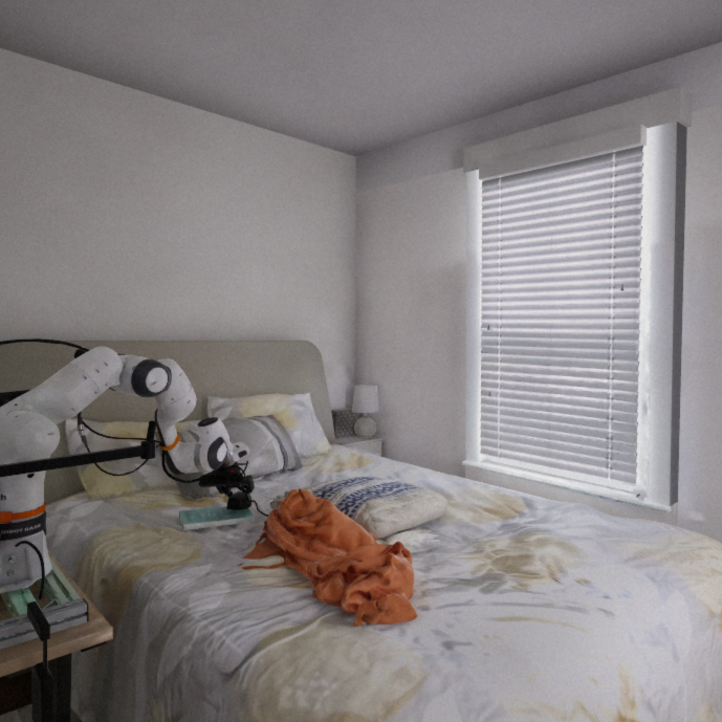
[INFO] camera-to-spot at pixel (291, 458) distance (m): 2.7
[INFO] the bedside lamp at pixel (363, 429) depth estimate (m): 3.5
[INFO] depth of the orange blanket at pixel (353, 562) (m): 1.4
